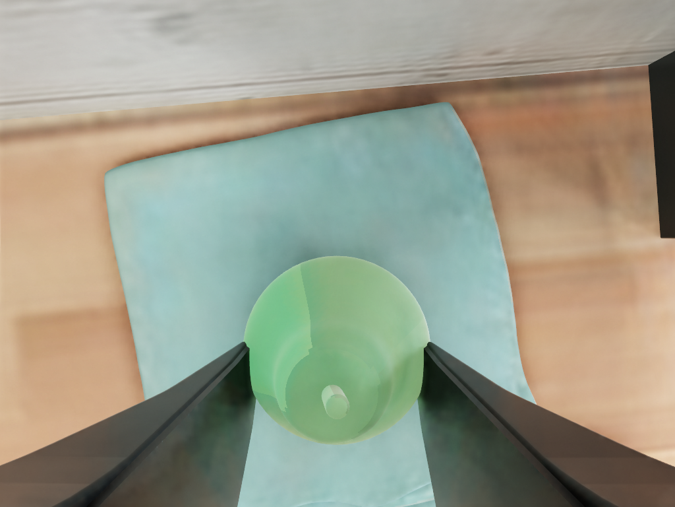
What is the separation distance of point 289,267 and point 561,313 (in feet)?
0.26

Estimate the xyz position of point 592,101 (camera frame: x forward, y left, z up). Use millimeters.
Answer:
(149, -73, 44)

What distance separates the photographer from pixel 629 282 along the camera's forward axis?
5.95 inches

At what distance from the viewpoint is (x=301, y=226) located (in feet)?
0.46

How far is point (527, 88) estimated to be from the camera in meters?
0.15

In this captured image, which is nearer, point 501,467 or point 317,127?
point 501,467

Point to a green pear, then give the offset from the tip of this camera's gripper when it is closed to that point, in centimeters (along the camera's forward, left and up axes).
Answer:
[318, 358], offset (-3.4, 0.2, 0.6)

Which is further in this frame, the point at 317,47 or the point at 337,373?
the point at 317,47

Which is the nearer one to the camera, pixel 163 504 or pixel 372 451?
pixel 163 504

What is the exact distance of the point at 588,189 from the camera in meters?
0.15

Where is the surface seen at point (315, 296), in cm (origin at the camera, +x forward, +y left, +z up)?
(10.0, 0.4, -0.8)

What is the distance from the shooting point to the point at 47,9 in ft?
0.28

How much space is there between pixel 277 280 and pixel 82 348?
7.6 centimetres

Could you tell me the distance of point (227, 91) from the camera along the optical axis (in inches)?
5.47

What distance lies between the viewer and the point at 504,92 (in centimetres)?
14.9

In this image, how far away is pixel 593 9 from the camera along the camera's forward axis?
10.5 cm

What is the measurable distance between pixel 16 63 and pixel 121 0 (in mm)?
39

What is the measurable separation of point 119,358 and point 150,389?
0.01 m
